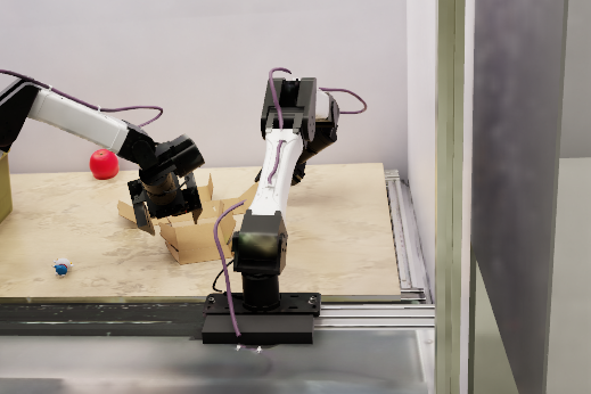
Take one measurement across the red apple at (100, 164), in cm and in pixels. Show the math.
Physical span ~ 7.6 cm
Endpoints: (89, 164), (118, 164)
Span in pixels = 118 - 89 = 29 px
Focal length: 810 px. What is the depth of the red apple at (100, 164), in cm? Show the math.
Distance from the camera = focal length * physical span / span in pixels = 810 * 7.6 / 29 = 212.3 cm
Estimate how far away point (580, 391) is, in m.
1.147
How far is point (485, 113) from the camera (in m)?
1.483
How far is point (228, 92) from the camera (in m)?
2.098
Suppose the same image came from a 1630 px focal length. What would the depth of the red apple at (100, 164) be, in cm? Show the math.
Distance from the camera = focal length * physical span / span in pixels = 1630 * 7.6 / 29 = 427.2 cm
